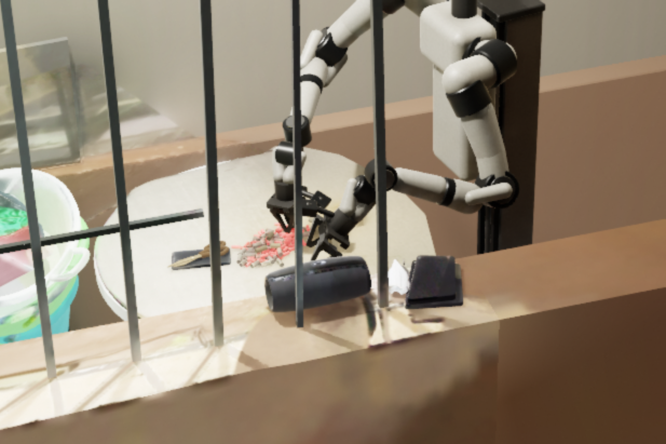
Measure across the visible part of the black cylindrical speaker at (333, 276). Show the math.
Actual size ~ 9.5 cm
Opposite edges: (330, 258), (339, 302)
Size in pixels = sqrt((339 - 330)**2 + (302 - 258)**2) = 45 px
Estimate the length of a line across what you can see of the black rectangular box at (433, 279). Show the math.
Actual size ~ 9.5 cm
Opposite edges: (411, 279), (455, 279)
Size in pixels = 455 - 411 = 44 px
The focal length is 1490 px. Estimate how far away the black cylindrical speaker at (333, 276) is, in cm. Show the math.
Distance = focal length * actual size / size in pixels = 1490 * 9.5 / 45 = 314.6 cm
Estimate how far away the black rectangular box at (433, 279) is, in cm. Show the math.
Distance = focal length * actual size / size in pixels = 1490 * 9.5 / 44 = 321.7 cm
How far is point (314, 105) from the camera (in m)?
3.597
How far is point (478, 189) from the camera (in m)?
3.360
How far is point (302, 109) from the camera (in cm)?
356.5
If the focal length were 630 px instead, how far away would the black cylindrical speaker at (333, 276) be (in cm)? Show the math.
Distance = focal length * actual size / size in pixels = 630 * 9.5 / 45 = 133.0 cm
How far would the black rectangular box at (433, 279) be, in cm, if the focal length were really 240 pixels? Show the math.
Distance = focal length * actual size / size in pixels = 240 * 9.5 / 44 = 51.8 cm
